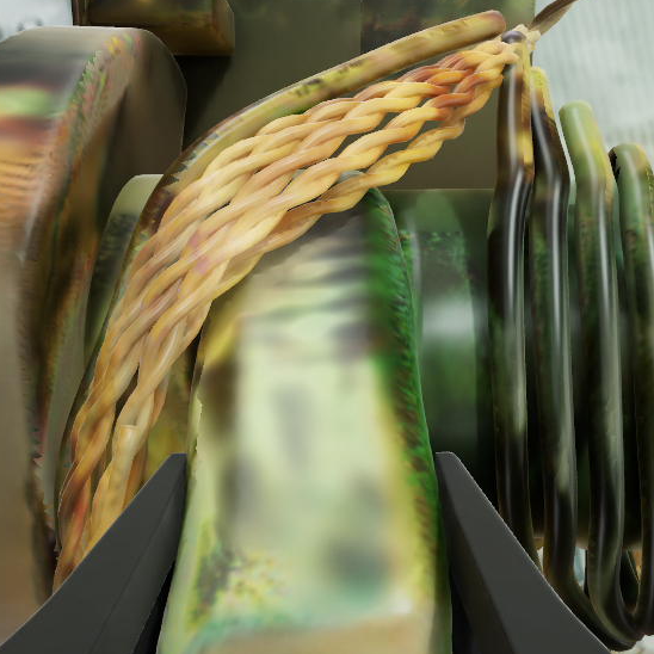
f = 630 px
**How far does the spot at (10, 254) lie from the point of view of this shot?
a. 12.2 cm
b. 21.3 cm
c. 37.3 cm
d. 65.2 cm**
a.

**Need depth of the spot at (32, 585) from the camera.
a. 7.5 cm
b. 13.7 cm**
b.

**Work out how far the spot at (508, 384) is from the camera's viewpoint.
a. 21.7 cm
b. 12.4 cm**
b.

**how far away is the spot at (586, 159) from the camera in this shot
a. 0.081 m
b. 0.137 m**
b.

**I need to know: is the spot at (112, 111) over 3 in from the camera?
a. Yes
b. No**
a.

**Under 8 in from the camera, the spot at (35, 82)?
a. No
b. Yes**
b.

